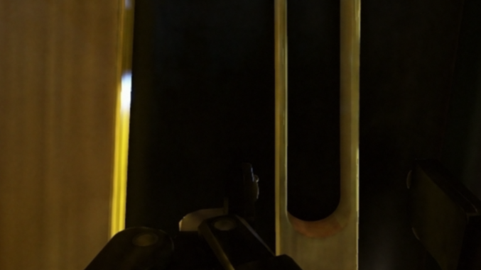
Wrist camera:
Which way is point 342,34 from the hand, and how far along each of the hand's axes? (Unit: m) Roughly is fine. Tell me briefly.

Go 0.00 m to the right, 0.04 m up and 0.02 m forward.

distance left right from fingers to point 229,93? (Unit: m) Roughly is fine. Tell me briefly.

Around 0.03 m to the left.

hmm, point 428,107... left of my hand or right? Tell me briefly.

right

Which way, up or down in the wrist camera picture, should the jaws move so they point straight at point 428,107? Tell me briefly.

In the picture, up.

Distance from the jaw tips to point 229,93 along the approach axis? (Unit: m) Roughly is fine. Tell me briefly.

0.02 m ahead.

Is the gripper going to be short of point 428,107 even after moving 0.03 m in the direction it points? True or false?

False.

